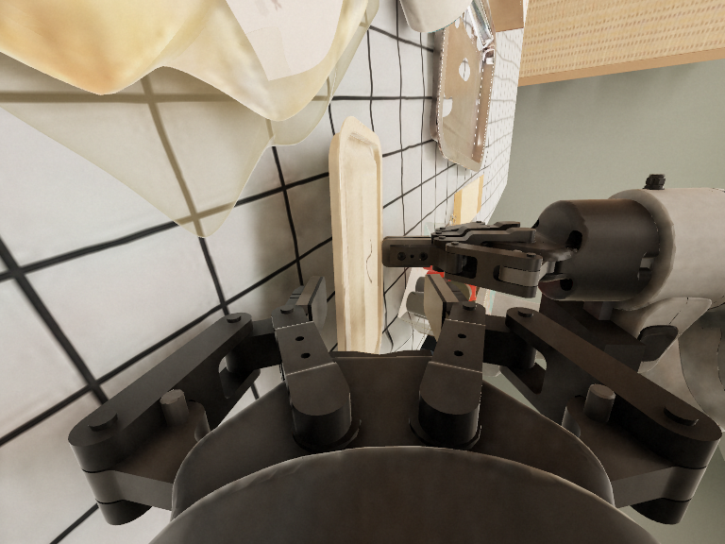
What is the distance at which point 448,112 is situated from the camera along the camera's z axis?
1.110ft

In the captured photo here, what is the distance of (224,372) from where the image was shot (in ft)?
0.370

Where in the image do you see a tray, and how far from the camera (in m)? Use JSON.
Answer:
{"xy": [448, 131], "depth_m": 0.351}

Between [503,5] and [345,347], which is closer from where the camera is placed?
[345,347]

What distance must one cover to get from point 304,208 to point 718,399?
0.300 meters

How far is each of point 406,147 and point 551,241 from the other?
136 mm

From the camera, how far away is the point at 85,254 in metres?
0.085

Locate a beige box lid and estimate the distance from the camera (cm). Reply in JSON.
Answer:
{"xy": [362, 324], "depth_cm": 17.0}

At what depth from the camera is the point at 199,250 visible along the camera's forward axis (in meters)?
0.114

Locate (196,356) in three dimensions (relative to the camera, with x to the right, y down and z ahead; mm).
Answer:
(-49, 25, 89)

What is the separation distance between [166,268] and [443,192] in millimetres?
334

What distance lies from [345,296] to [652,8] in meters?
1.577

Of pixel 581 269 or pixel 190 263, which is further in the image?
pixel 581 269

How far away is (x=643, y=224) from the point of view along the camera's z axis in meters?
0.191

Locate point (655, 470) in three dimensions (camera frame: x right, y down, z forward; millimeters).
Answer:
(59, 40, 60)

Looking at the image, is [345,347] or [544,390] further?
[345,347]

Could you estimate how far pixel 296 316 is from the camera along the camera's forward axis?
0.111 m

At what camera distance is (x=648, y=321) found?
20.5 centimetres

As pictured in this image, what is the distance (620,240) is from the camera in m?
0.190
